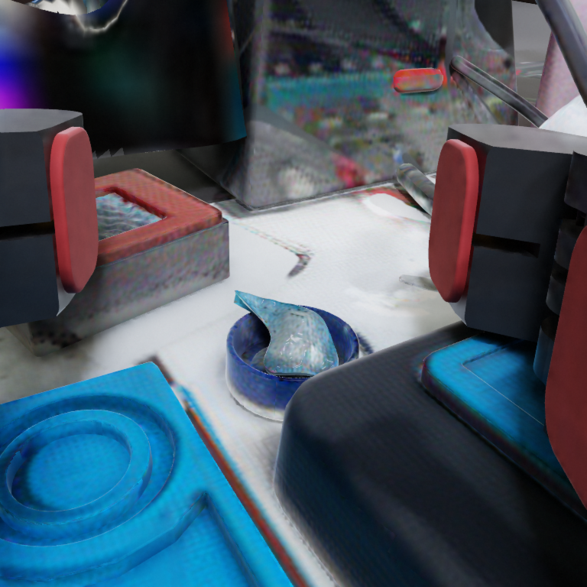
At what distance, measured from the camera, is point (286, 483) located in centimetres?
12.9

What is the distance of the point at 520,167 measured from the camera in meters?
0.122

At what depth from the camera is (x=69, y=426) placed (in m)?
0.146

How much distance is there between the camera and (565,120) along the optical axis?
0.543ft

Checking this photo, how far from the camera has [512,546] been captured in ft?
0.327

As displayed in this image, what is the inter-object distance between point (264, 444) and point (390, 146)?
0.180 metres

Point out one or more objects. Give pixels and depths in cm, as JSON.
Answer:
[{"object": "small crumpled scrap", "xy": [306, 332], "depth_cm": 16.3}]

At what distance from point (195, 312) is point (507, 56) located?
21.5 centimetres

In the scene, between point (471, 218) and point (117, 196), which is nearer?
point (471, 218)

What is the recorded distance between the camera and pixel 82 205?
0.467 feet

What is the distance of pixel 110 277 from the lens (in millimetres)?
181

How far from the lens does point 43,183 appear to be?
0.406 ft

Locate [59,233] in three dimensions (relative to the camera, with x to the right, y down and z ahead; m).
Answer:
(-0.047, -0.012, 0.130)

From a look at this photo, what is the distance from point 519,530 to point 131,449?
0.080 m

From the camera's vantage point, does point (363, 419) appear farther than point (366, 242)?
No

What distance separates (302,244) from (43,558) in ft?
0.489

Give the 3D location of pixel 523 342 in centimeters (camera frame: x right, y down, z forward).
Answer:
(5.0, 1.1, 14.0)
